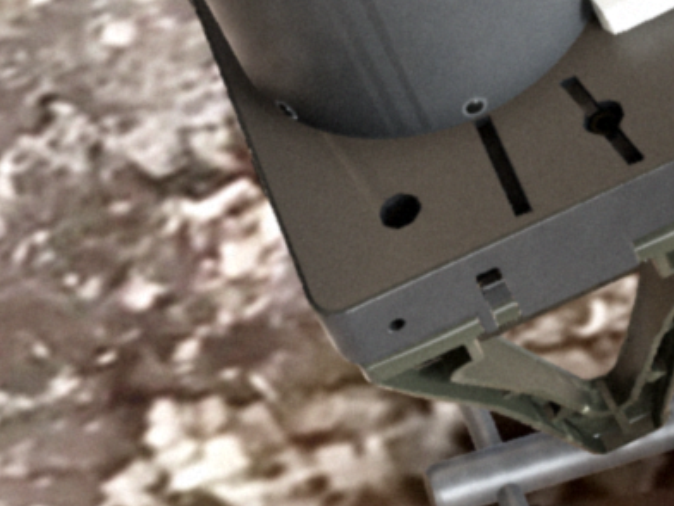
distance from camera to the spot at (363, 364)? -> 47.4 cm.
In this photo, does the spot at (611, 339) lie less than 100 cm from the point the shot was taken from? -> Yes.
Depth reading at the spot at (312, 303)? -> 44.8 cm.
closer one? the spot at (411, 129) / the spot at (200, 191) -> The spot at (411, 129).
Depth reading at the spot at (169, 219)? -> 62.5 cm.
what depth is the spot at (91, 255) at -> 62.1 cm.
